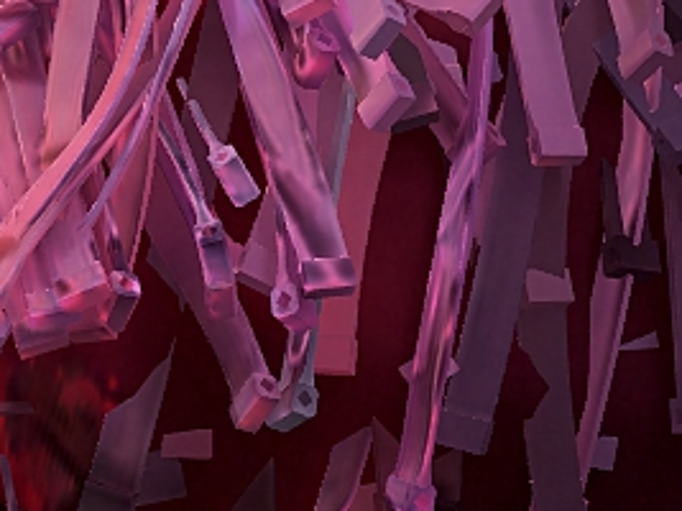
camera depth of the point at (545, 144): 2.30 m
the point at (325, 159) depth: 2.31 m
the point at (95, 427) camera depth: 2.33 m
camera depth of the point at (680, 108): 2.33 m
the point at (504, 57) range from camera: 2.34 m
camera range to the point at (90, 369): 2.32 m
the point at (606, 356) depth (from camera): 2.34 m
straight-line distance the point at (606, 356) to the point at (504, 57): 0.11 m
